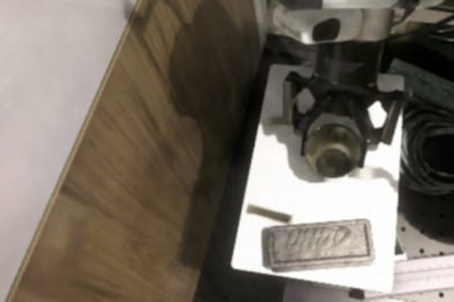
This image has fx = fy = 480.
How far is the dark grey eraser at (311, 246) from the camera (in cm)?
57.6
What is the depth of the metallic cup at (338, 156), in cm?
60.6
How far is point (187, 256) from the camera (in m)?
1.181
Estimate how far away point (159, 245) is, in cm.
96.4
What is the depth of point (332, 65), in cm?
52.5
